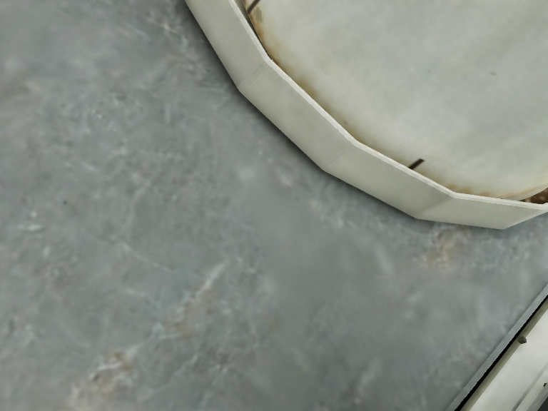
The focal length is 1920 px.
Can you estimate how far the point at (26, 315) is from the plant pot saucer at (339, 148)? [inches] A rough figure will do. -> Approx. 4 in
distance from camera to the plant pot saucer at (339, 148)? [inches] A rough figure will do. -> Approx. 21 in
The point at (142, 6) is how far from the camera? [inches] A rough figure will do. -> Approx. 21 in
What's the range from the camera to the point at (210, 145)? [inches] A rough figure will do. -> Approx. 20 in
